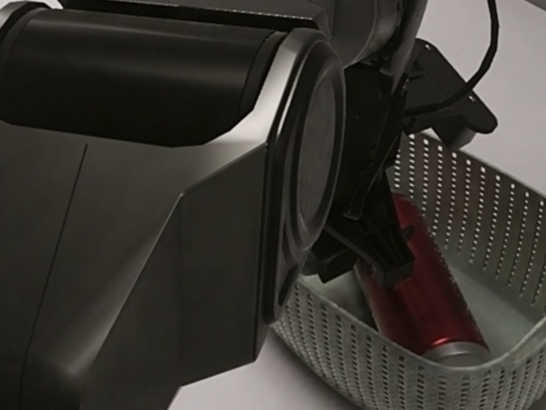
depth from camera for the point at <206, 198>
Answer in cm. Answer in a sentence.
I'd estimate 26.4 cm.
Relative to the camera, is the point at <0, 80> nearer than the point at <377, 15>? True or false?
True.
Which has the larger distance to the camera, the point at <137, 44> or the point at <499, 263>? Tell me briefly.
The point at <499, 263>, by depth.
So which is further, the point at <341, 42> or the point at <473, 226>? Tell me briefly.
Farther: the point at <473, 226>
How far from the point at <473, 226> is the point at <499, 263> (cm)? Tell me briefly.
Straight line: 2.9 cm.
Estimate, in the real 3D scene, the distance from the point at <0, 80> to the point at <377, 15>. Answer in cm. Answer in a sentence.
It's about 20.3 cm.
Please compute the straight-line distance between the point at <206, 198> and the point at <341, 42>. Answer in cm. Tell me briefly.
Estimated: 19.4 cm.
